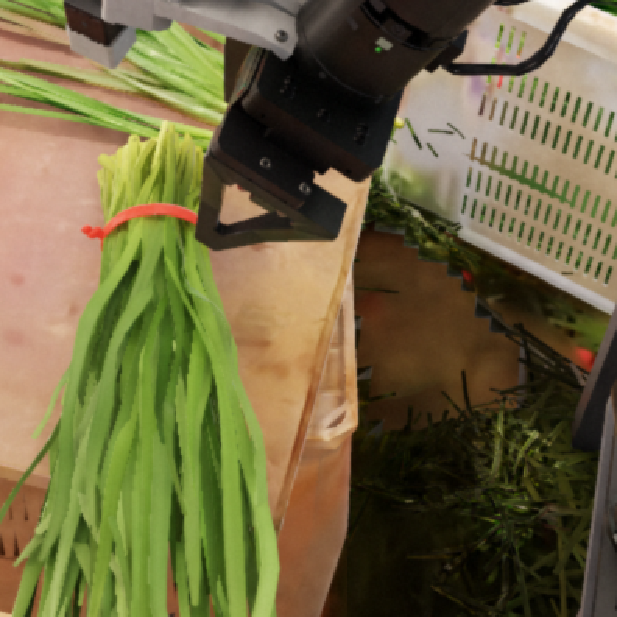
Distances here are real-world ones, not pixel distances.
What's the length of the vector from pixel column 50, row 176 to pixel column 123, row 175?
Approximately 3.4 in.
what's the real distance pixel column 42, row 153 to pixel column 273, row 384
Approximately 10.7 in.
distance from camera to pixel column 614, row 222?
Approximately 59.3 in.
Compare the depth of pixel column 273, row 384 and pixel column 438, row 581; which is closer to the camera?
Pixel column 273, row 384.
What's the straight distance from pixel column 438, row 581 over to pixel column 614, row 222?
Approximately 16.5 in.
